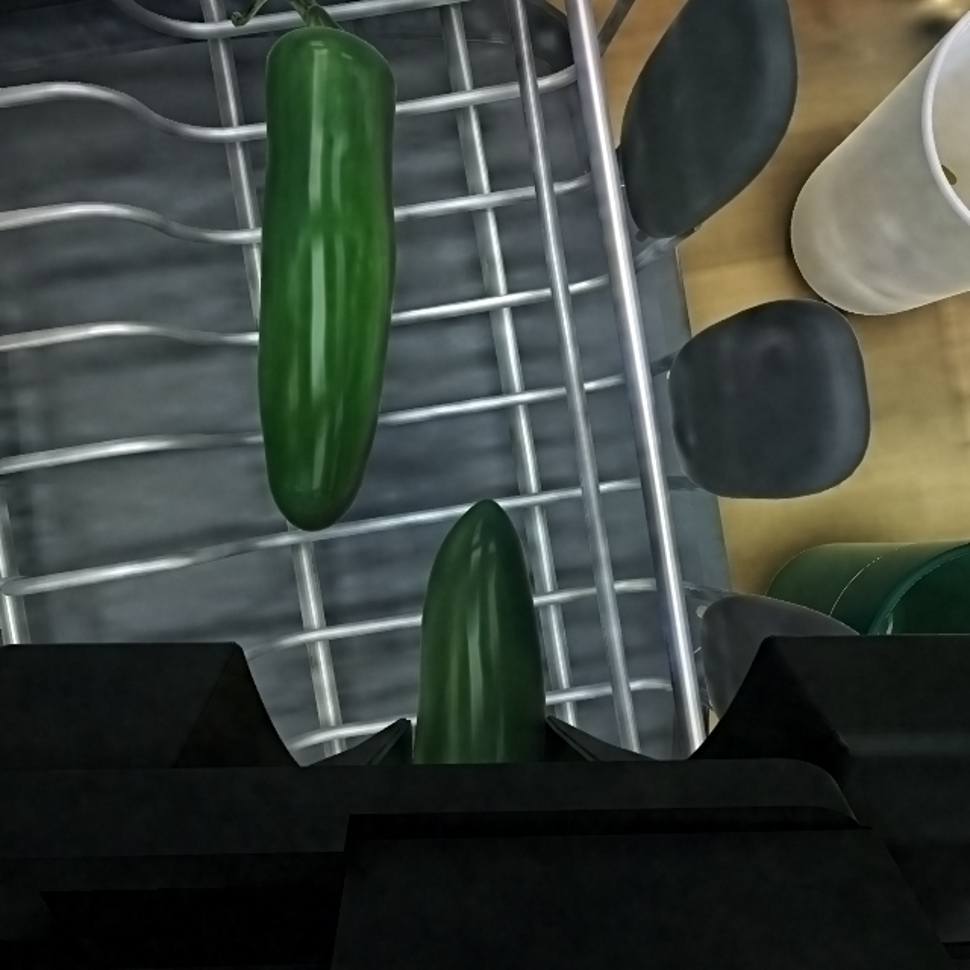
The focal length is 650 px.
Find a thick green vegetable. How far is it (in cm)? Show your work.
Pixel: (341, 202)
Endpoints: (321, 530), (335, 21)
Span in the image = √((335 - 321)² + (530 - 21)²) = 509 px
Real span ≈ 12.6 cm
Depth = focal length · real span / span in the image = 650 · 12.6 / 509 = 16.1 cm
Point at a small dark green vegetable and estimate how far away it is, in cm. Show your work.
Pixel: (487, 693)
Endpoints: (421, 631), (538, 631)
Span in the image = 538 - 421 = 117 px
Real span ≈ 2.6 cm
Depth = focal length · real span / span in the image = 650 · 2.6 / 117 = 14.4 cm
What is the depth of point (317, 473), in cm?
16.8
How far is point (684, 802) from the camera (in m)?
0.035
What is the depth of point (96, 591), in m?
0.215
